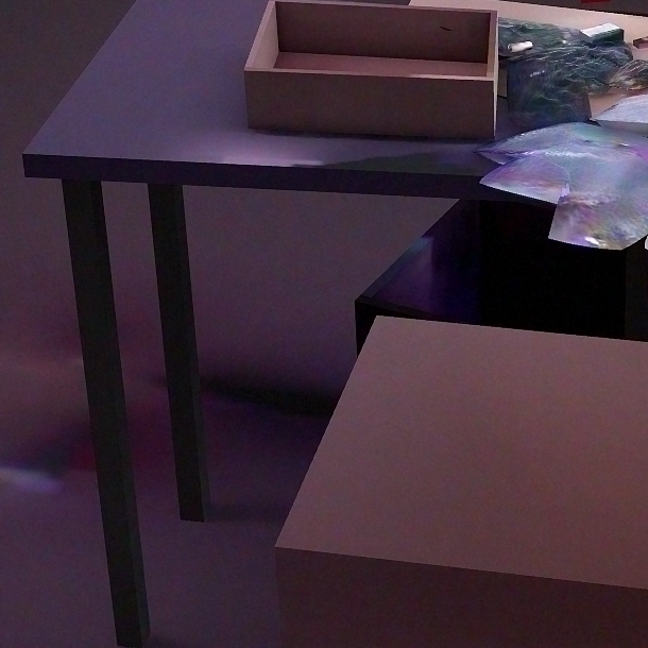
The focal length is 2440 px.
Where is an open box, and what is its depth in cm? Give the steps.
Location: (364, 64)
Endpoints: (246, 62), (498, 73)
Size in the image = √((498 - 246)² + (73 - 62)²) = 252 px
Physical size ≈ 29.4 cm
Distance = focal length · physical size / size in the image = 2440 · 29.4 / 252 = 284.7 cm
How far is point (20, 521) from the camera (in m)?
3.48
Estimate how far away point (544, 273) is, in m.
3.41
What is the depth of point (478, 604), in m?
1.81
